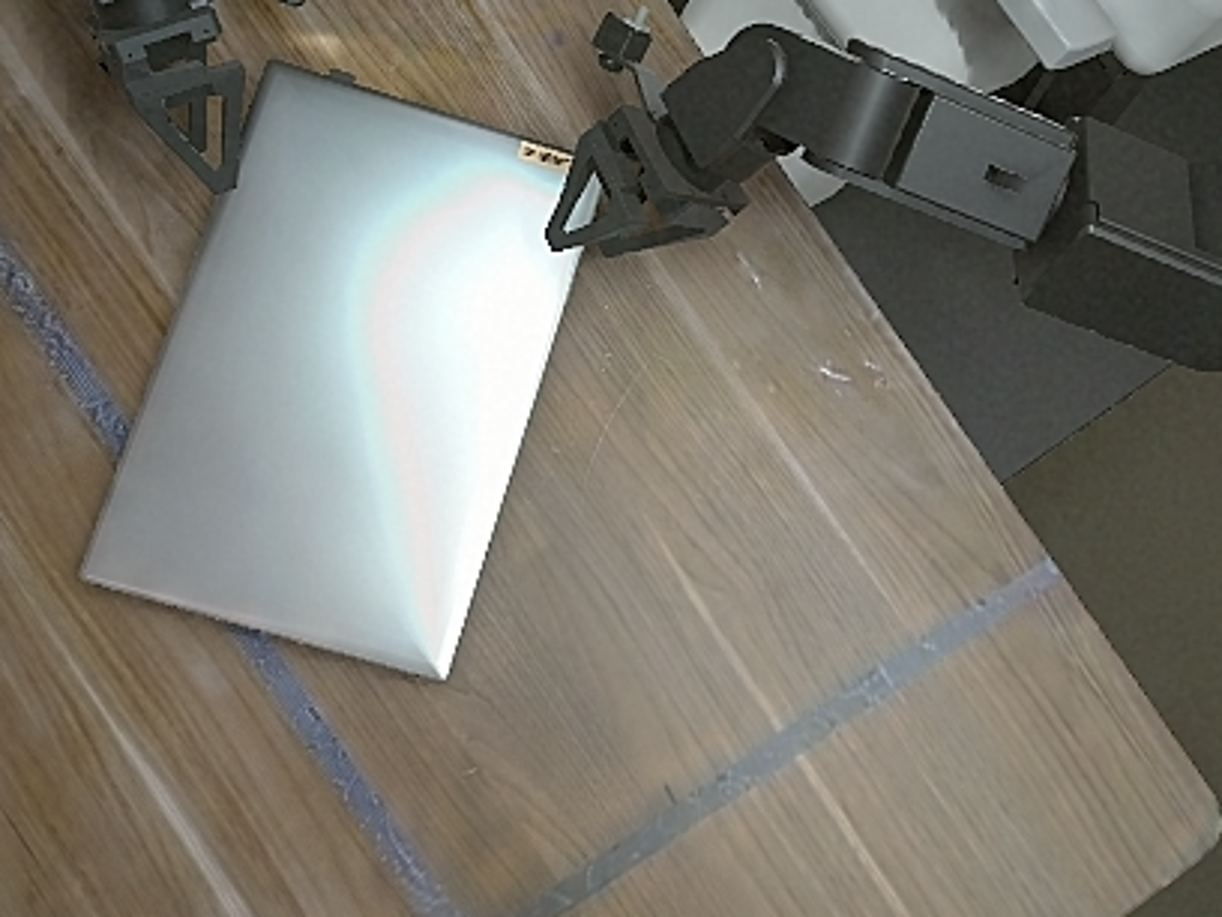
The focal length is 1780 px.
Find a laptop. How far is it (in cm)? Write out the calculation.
Location: (369, 274)
Endpoints: (260, 632), (428, 105)
Size in pixels = √((428 - 260)² + (632 - 105)²) = 553 px
Real size ≈ 36.5 cm
Depth = focal length · real size / size in pixels = 1780 · 36.5 / 553 = 117.5 cm
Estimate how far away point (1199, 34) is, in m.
1.314
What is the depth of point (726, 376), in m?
1.211
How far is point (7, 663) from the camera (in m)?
1.114
